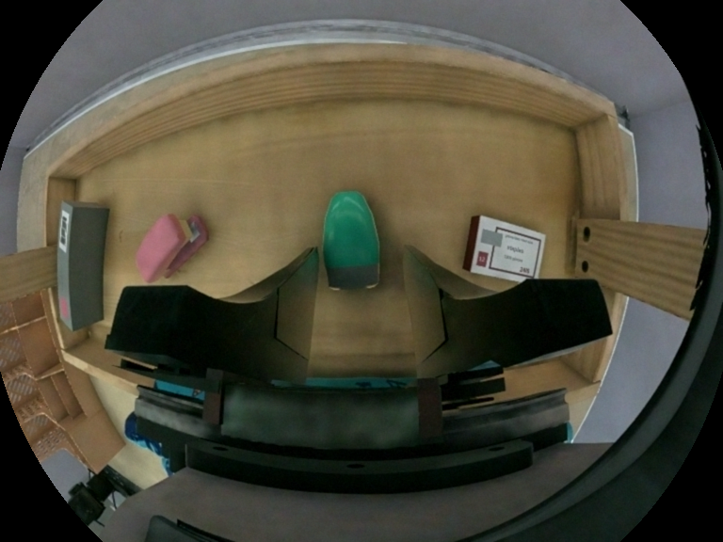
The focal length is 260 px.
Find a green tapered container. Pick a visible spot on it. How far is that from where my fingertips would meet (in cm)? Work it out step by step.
Where the fingertips would meet: at (361, 242), depth: about 14.2 cm
Green tapered container: at (351, 214), depth: about 14.3 cm
Ahead = object depth - fingertip depth = 14.3 - 14.2 = 0.1 cm
Right of the fingertips: about -0.6 cm
Down from the fingertips: about -1.6 cm
Total distance = sqrt(ahead^2 + right^2 + down^2) = sqrt(0.1^2 + (-0.6)^2 + (-1.6)^2) = 1.7 cm
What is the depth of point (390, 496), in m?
0.021
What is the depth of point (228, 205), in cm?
16.6
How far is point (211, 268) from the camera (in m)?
0.174
